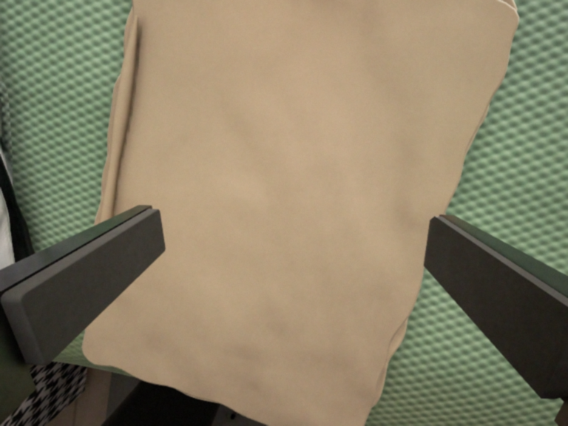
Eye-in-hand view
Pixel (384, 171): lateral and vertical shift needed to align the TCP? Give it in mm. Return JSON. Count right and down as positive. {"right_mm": 51, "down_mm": -6}
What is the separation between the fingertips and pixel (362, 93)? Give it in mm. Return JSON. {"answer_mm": 106}
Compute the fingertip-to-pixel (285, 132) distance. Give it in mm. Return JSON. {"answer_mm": 89}
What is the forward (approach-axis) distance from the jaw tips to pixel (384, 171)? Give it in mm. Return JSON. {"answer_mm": 77}
